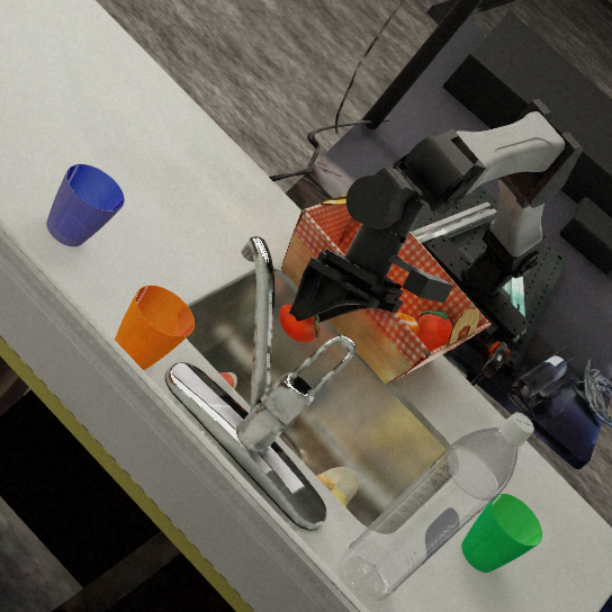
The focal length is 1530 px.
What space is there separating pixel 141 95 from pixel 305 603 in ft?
2.884

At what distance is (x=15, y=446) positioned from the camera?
214.8cm

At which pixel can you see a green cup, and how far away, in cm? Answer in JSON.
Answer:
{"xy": [510, 518], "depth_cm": 189.3}

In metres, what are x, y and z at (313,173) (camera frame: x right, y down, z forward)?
(0.011, -0.208, 2.403)

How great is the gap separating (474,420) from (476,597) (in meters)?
0.327

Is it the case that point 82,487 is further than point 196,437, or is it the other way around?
point 82,487

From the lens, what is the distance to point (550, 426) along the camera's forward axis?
2306 millimetres

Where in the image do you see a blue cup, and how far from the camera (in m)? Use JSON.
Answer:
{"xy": [93, 200], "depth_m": 1.857}

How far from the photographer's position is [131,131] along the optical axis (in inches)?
82.16

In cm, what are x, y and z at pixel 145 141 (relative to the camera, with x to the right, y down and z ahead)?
(-21.9, -22.5, 209.1)

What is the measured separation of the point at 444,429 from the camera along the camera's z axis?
2.040m

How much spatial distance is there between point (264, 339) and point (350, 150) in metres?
0.834

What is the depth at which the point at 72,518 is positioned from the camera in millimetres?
2127

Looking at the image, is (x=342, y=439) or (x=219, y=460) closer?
(x=219, y=460)

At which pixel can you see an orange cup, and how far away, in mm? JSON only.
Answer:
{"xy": [152, 317], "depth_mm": 1774}

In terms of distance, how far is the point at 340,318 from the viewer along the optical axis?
2028 mm

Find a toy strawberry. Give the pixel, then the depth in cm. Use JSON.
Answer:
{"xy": [308, 327], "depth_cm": 188.3}

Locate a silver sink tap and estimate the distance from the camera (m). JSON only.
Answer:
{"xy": [263, 350], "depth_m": 1.765}

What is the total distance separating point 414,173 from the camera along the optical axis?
1851 millimetres

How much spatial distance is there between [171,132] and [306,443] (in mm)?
475

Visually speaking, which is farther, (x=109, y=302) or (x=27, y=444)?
(x=27, y=444)

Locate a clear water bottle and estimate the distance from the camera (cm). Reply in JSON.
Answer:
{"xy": [366, 565], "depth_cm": 169.2}

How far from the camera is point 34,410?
85.13 inches
